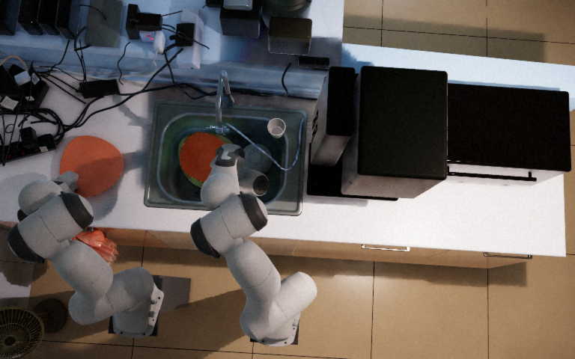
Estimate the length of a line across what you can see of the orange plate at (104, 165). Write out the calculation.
Real size ≈ 22.9 cm
Edges: (71, 140), (109, 187)
Size in the image = √((109 − 71)² + (187 − 140)²) = 60 px
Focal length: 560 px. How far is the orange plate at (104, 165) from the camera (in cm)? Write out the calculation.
Distance = focal length × real size ÷ size in the image = 560 × 22.9 ÷ 60 = 213.7 cm
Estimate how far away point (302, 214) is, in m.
2.102
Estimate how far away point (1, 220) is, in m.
2.063
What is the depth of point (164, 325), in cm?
284.9
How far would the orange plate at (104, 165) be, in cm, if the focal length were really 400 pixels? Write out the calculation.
Distance = focal length × real size ÷ size in the image = 400 × 22.9 ÷ 60 = 152.7 cm
